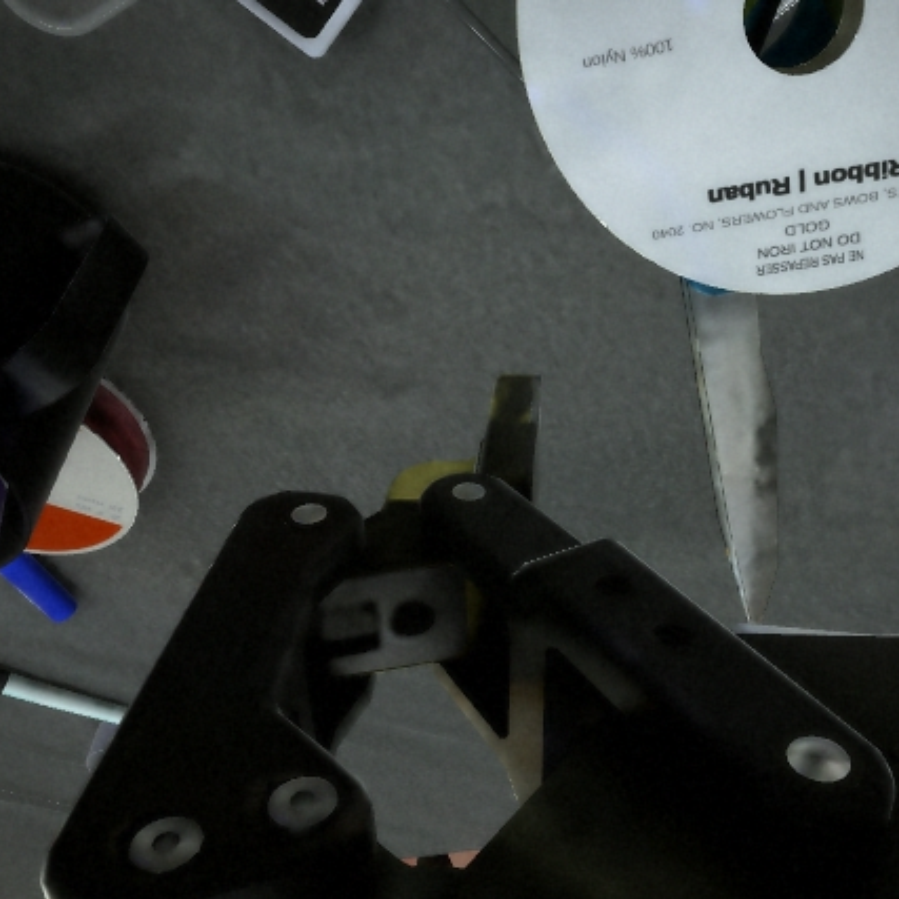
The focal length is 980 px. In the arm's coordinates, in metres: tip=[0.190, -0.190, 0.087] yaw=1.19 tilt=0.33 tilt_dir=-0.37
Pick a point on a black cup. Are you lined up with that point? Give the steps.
Black cup: at (47, 291)
Spot straight below the gripper: (740, 288)
Offset right in the picture ≈ -0.180 m
Offset up in the picture ≈ -0.055 m
Picture right, in the arm's axes = (cos(yaw), sin(yaw)) = (cos(1.19), sin(1.19)) = (0.372, 0.928)
Picture up, in the arm's axes = (-sin(yaw), cos(yaw)) = (-0.928, 0.372)
Move = offset right × picture right + offset up × picture up = -0.180 × (0.372, 0.928) + (-0.055) × (-0.928, 0.372) = (-0.016, -0.188) m
New position = tip + move = (0.190, -0.190) + (-0.016, -0.188) = (0.174, -0.378) m
Length of the move = √((-0.016)² + (-0.188)²) = 0.189 m
Lined up (within 0.02 m)? 0.189 ≥ 0.02, so no
